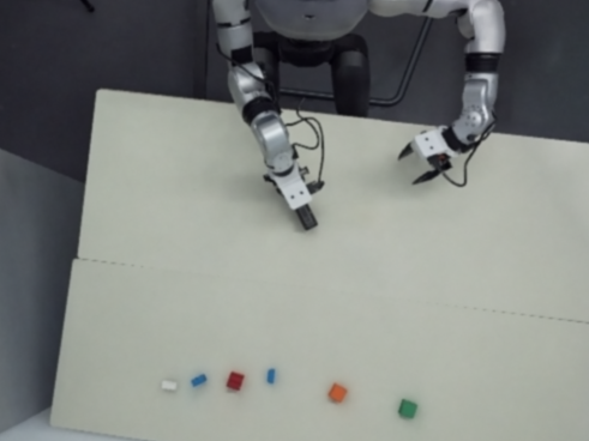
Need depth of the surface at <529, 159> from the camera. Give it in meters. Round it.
1.4 m

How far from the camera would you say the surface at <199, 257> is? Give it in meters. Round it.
1.3 m

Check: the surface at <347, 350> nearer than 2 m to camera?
yes

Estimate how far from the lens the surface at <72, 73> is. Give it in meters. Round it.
2.2 m

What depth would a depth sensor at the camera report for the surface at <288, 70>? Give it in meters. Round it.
2.2 m

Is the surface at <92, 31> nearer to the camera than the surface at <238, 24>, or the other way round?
the surface at <238, 24>

